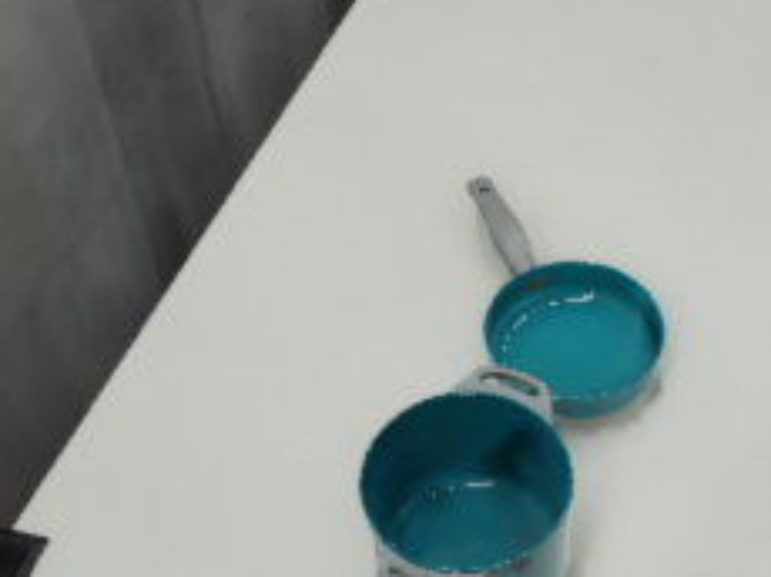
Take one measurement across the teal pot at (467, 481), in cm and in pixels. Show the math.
Actual span ≈ 11.8 cm
Edge pixels: (369, 524), (572, 481)
Apparent span = √((572 - 369)² + (524 - 481)²) = 208 px
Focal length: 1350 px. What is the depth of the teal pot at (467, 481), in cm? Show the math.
Depth = focal length × actual span / apparent span = 1350 × 11.8 / 208 = 76.6 cm
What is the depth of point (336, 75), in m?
1.05
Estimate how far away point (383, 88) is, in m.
1.03
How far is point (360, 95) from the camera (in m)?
1.03
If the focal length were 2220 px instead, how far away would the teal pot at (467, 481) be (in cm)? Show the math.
Depth = focal length × actual span / apparent span = 2220 × 11.8 / 208 = 125.9 cm
